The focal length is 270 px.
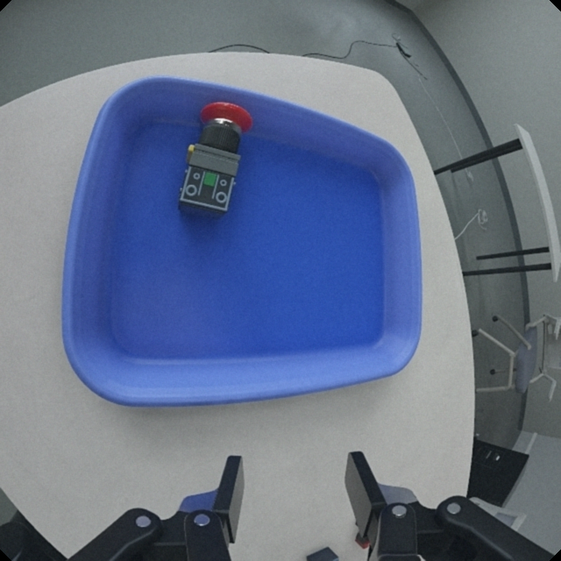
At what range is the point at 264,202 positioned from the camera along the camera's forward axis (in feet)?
0.659

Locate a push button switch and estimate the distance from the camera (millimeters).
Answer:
[219,121], 154 millimeters

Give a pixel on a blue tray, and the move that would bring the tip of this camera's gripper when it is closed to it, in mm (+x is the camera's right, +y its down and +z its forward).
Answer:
[271, 265], offset (-14, -99, 96)

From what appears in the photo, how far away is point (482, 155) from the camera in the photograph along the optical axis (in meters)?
1.157

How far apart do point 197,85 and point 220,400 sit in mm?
213

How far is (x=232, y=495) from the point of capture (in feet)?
0.242

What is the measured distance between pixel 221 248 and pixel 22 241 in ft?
0.504

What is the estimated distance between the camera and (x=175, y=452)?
0.163m

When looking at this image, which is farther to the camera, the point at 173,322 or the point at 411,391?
the point at 411,391

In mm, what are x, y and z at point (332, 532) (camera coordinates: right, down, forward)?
(63, 304, 217)

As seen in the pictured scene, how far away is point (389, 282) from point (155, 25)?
5.267 ft

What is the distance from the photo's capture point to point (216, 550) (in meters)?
0.045

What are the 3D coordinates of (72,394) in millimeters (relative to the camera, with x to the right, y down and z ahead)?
(-146, 80, 136)

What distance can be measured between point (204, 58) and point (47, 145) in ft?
0.531

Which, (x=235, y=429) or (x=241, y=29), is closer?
(x=235, y=429)

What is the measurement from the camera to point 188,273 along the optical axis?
175mm

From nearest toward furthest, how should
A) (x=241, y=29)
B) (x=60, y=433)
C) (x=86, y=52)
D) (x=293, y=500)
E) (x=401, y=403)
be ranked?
(x=60, y=433) < (x=293, y=500) < (x=401, y=403) < (x=86, y=52) < (x=241, y=29)

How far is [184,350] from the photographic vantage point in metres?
0.170

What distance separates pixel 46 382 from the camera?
12.8cm
